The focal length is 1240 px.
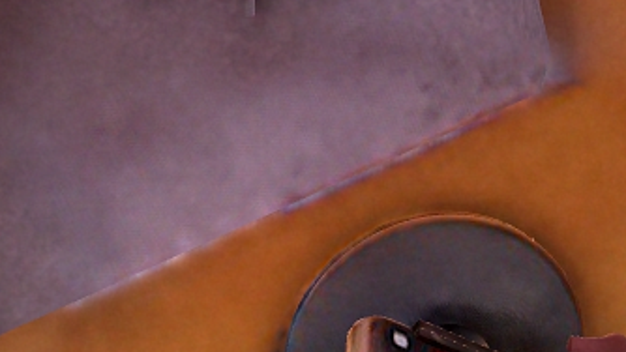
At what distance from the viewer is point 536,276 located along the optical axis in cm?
31.9

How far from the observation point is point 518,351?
0.322 metres

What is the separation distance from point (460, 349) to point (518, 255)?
57 mm

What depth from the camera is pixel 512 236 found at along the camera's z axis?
1.036 feet

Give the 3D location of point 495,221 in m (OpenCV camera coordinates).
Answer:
(0.047, 0.012, 0.315)

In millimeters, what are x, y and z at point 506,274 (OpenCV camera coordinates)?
(50, 25, 317)

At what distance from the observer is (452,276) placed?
0.314 m

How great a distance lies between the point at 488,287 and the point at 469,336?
14 mm

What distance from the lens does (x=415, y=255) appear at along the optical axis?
311 mm

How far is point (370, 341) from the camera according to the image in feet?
0.848

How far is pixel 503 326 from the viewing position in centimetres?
31.9

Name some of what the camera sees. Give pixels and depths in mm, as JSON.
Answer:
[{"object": "round phone stand", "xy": [473, 315], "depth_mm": 317}]

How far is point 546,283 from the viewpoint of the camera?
1.050 feet
